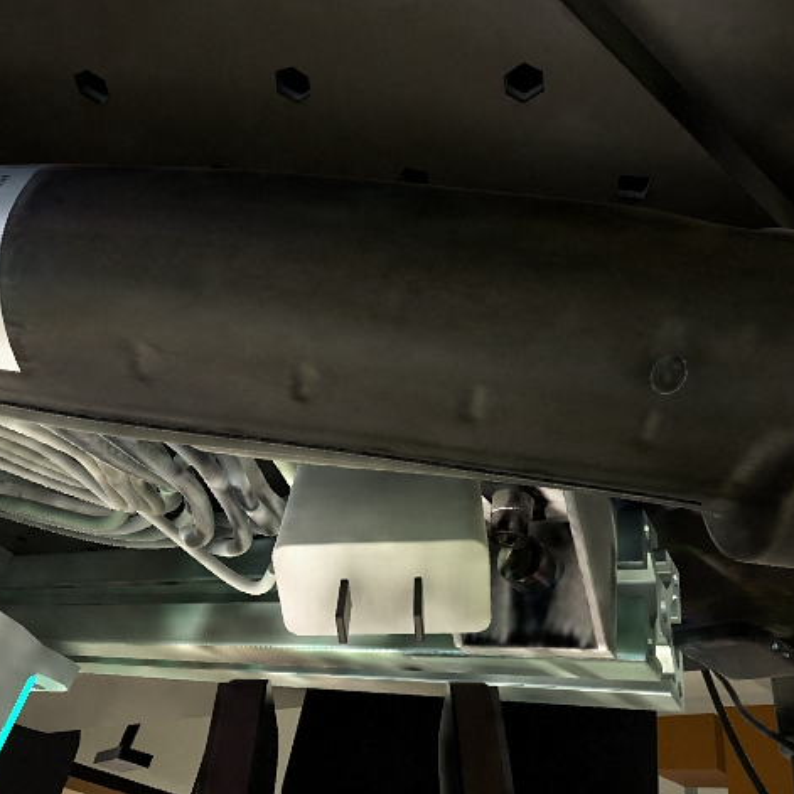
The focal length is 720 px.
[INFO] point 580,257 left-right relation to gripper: right
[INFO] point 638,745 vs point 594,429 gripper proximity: point 594,429
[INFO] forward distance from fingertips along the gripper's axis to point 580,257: 1.9 cm
